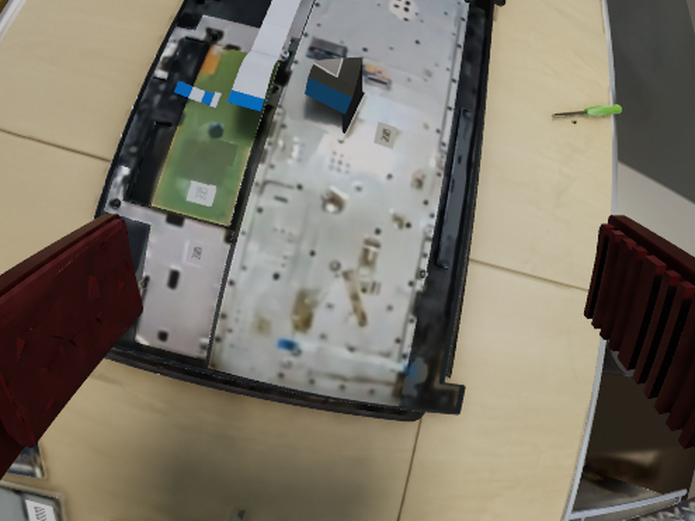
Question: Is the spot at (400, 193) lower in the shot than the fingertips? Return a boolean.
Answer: false

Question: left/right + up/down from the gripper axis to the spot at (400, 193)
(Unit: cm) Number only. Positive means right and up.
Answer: (1.9, -3.8)

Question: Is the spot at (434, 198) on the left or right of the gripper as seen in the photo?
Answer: right

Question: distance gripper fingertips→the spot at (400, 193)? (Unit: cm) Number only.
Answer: 20.4

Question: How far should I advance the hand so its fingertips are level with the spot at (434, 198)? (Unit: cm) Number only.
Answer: 20.5

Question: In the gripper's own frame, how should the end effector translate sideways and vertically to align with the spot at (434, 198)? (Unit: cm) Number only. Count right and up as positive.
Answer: (4.1, -4.3)

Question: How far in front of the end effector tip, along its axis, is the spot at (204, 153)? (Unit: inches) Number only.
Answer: 6.9

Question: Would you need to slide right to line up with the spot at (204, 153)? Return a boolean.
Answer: false

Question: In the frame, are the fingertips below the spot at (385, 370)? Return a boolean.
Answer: false

